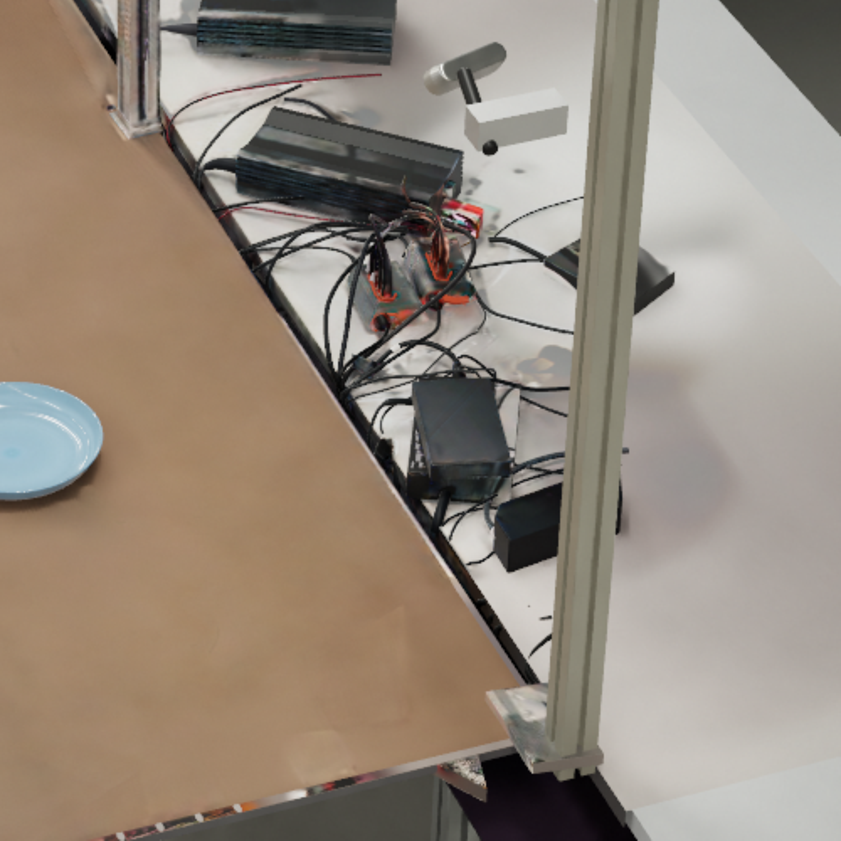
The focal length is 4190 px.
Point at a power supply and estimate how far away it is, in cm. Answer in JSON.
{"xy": [261, 32], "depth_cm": 515.8}
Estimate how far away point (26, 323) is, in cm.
470.4
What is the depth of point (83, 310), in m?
4.726
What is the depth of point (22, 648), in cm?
424.4
